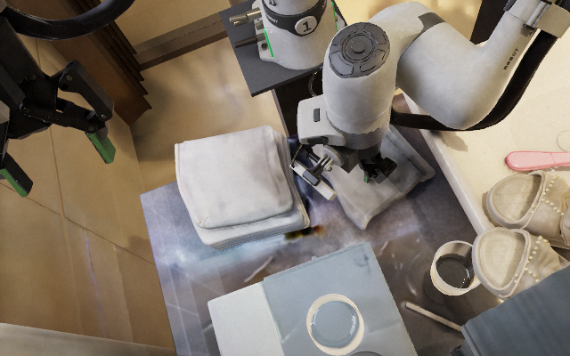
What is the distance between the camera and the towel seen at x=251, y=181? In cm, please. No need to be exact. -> 81
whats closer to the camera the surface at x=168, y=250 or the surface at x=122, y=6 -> surface at x=122, y=6
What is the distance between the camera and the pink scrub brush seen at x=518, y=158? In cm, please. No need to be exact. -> 76
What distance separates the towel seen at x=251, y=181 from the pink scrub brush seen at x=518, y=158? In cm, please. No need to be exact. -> 44
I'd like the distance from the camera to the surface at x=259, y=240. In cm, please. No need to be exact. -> 86
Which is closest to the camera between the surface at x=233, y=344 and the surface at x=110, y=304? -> surface at x=233, y=344
